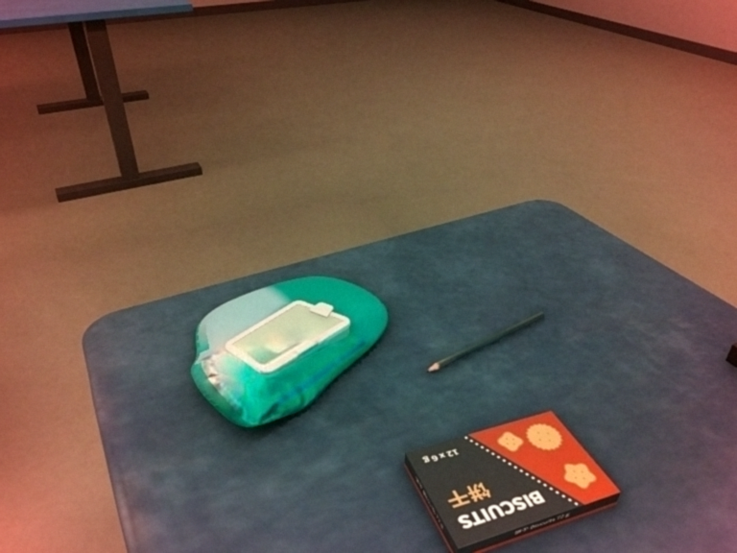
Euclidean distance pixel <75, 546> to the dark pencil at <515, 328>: 1.07 meters.
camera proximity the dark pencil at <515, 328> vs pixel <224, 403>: Pixel <224, 403>.
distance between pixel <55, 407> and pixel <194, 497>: 1.26 meters.
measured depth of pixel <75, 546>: 1.25 meters.
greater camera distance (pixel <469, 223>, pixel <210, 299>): Pixel <469, 223>.
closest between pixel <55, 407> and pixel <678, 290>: Pixel <678, 290>.
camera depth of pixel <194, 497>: 0.51 meters.
